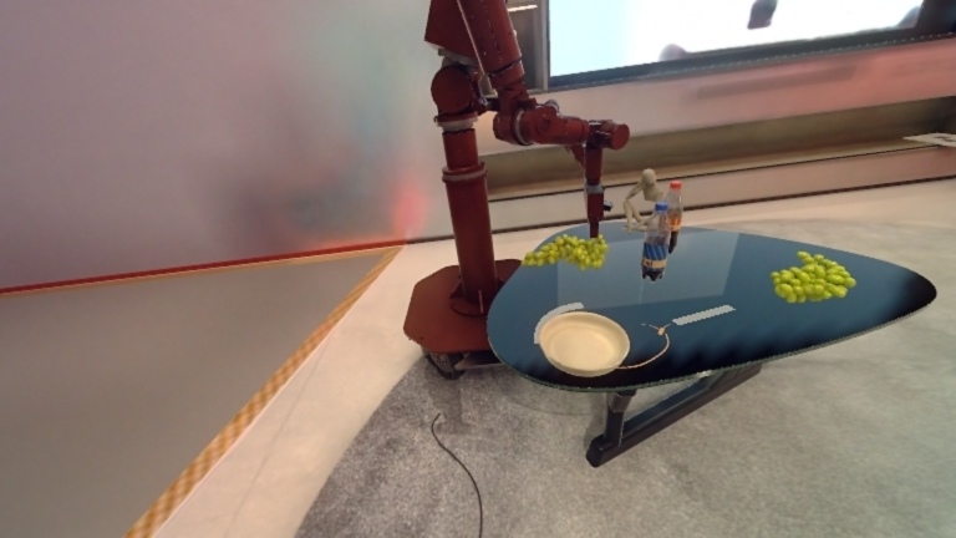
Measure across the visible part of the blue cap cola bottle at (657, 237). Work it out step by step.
True size ~ 20.4 cm
Edges: (651, 281), (661, 211)
Size in pixels = sqrt((661 - 651)**2 + (281 - 211)**2) = 71 px
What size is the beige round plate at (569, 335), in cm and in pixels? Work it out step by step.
True size ~ 19.6 cm
Edges: (539, 343), (629, 343)
Size in pixels = 629 - 539 = 90 px
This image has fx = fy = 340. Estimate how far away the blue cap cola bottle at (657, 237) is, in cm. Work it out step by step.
Depth = focal length * true size / size in pixels = 340 * 20.4 / 71 = 97.7 cm
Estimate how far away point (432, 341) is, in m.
1.110
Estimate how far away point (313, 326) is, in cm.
168.3
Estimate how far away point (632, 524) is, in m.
0.808
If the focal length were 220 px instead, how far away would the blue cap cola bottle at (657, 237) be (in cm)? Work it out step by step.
Depth = focal length * true size / size in pixels = 220 * 20.4 / 71 = 63.2 cm
